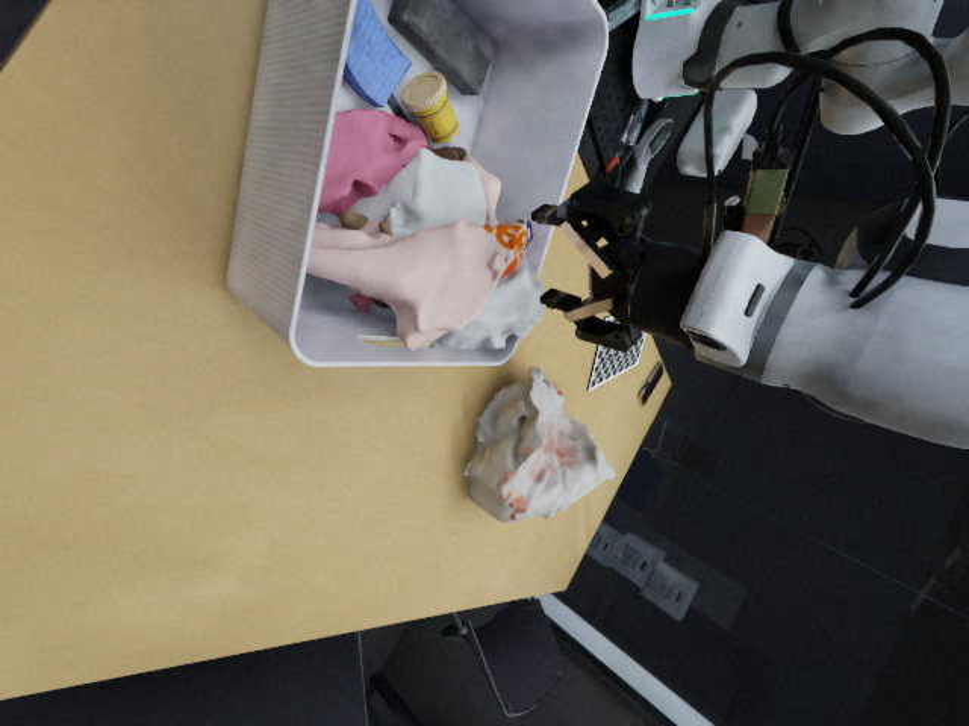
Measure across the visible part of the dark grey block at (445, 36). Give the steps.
Physical size ≈ 4.9 cm
Opposite edges: (424, 58), (459, 24)
Size in pixels = √((459 - 424)² + (58 - 24)²) = 49 px
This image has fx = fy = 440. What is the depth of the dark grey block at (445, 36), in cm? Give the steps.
Distance = focal length × physical size / size in pixels = 440 × 4.9 / 49 = 44.0 cm
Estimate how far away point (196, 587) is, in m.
0.52
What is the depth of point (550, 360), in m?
0.96
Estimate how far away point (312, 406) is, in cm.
54.6
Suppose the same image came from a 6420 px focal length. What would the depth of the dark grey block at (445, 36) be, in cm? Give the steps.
Distance = focal length × physical size / size in pixels = 6420 × 4.9 / 49 = 642.0 cm
